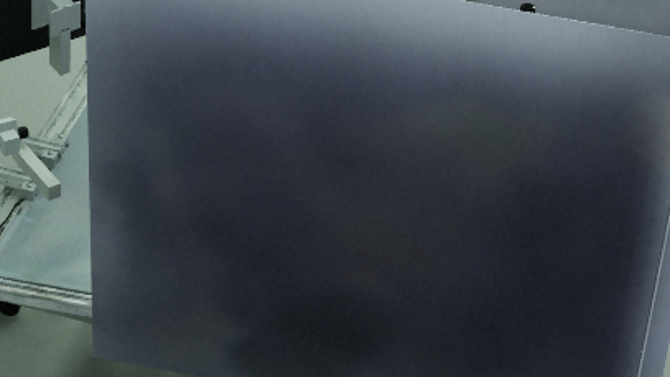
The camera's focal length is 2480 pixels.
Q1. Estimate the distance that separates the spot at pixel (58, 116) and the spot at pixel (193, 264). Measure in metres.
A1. 0.74 meters

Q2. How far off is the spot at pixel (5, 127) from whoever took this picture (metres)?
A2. 4.53 meters

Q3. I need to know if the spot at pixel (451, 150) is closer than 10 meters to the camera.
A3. Yes

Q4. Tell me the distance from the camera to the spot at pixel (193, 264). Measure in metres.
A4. 4.52 meters

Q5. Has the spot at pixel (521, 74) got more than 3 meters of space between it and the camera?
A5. Yes

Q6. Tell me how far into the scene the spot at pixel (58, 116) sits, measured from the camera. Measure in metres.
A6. 5.13 meters

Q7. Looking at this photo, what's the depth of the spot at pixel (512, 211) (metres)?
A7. 4.26 meters

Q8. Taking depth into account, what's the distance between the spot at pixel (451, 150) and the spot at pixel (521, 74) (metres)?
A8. 0.21 meters

